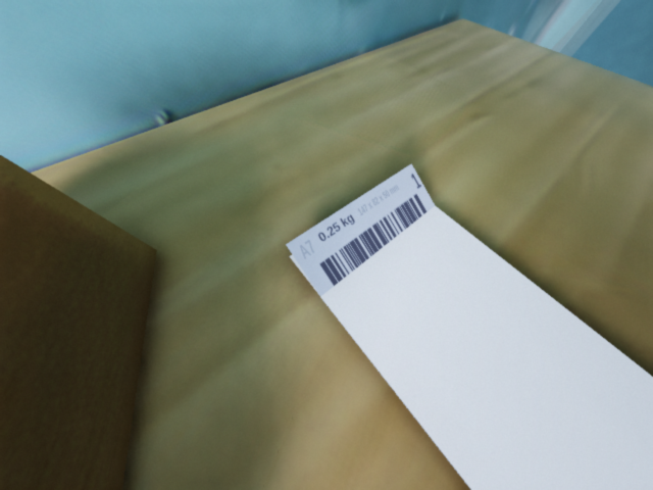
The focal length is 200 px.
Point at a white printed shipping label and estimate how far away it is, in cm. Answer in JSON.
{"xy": [335, 255], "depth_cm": 8.3}
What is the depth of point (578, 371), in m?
0.071
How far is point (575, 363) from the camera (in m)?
0.072
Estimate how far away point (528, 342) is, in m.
0.075
